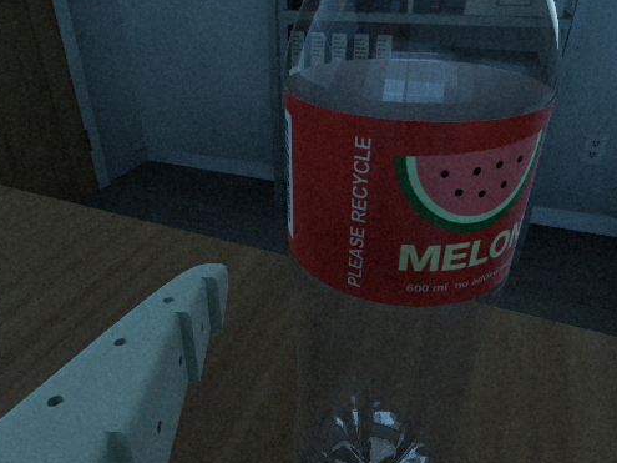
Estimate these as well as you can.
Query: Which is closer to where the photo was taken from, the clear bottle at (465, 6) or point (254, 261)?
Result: the clear bottle at (465, 6)
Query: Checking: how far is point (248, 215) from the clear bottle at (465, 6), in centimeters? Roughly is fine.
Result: 184 cm
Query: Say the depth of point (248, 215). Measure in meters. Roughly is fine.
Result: 1.89 m
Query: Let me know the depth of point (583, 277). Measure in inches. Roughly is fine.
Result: 60 in
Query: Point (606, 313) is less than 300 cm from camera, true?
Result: yes
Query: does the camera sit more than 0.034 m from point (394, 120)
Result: yes
